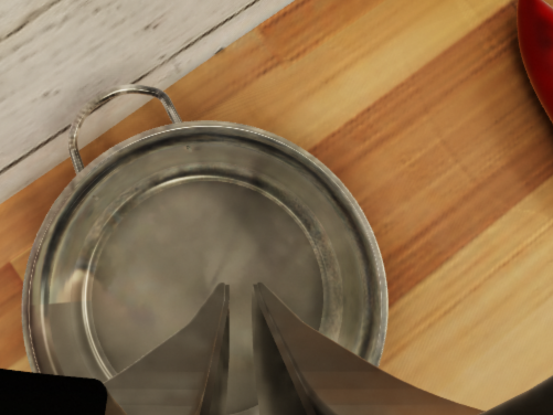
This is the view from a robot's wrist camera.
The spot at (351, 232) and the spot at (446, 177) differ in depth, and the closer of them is the spot at (351, 232).
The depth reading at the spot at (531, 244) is 18 cm.
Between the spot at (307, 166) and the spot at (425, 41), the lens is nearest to the spot at (307, 166).
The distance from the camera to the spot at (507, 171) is 18 cm.
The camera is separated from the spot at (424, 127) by 18 cm.
